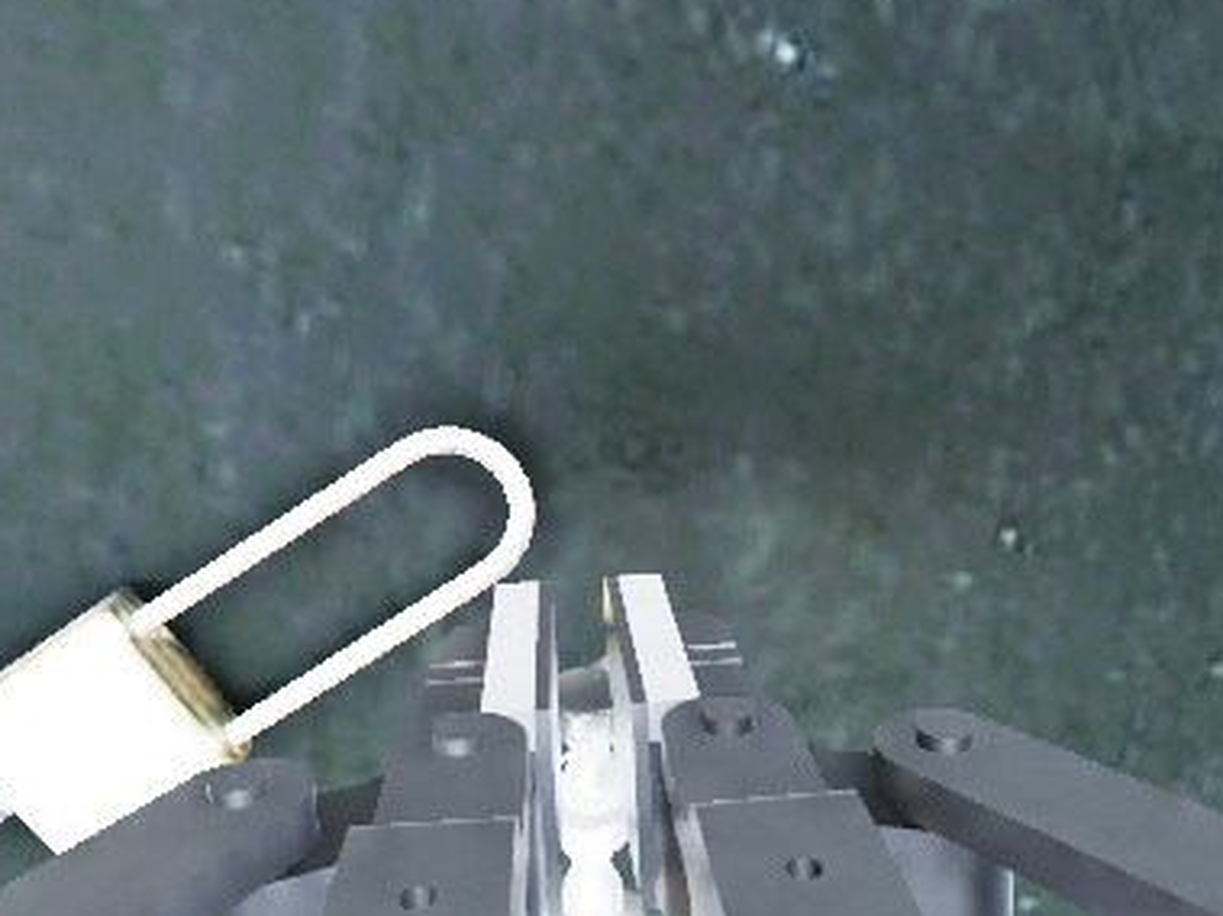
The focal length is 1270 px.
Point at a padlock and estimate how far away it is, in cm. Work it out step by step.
Location: (111, 669)
Endpoints: (181, 581), (261, 731)
Apparent size = √((261 − 181)² + (731 − 581)²) = 170 px
True size ≈ 3.0 cm
Depth = focal length × true size ÷ apparent size = 1270 × 3.0 ÷ 170 = 22.4 cm
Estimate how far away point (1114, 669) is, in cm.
23.6
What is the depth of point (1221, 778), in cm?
24.1
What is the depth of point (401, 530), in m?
0.226
